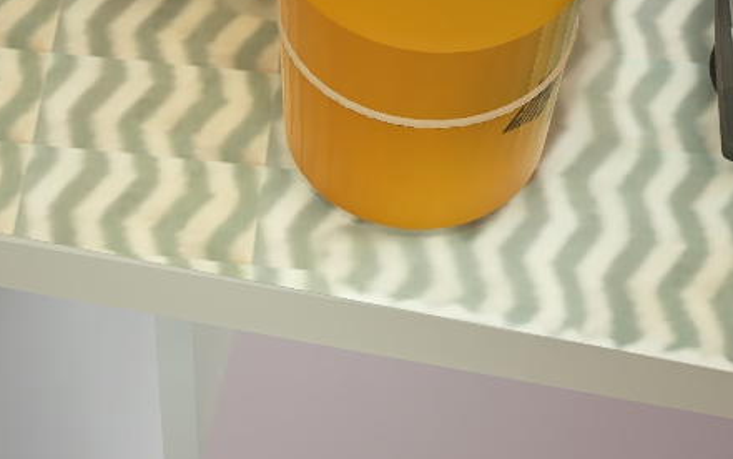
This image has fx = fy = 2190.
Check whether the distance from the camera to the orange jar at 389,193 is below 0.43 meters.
No
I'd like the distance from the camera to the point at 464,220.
0.740 meters
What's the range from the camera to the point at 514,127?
0.704 meters
